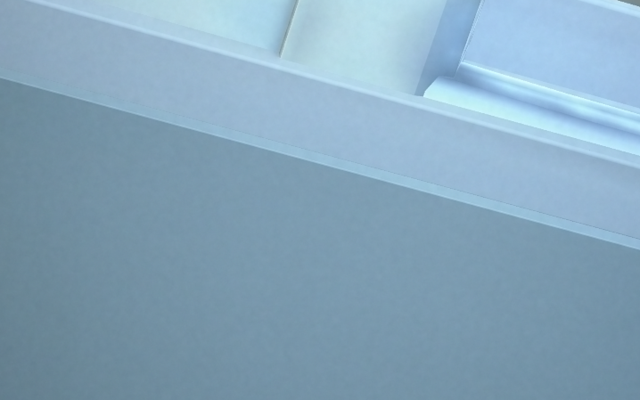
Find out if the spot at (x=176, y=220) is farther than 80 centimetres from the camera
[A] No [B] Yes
B
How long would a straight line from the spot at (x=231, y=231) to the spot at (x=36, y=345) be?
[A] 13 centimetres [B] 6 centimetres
A
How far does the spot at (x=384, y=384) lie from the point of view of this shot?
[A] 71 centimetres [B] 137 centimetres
B
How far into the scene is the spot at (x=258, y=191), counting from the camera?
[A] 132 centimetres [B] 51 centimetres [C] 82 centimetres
A
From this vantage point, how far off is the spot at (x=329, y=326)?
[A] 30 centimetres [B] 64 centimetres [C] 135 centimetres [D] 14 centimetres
C
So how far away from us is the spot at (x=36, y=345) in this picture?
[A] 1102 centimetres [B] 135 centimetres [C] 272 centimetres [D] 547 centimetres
B
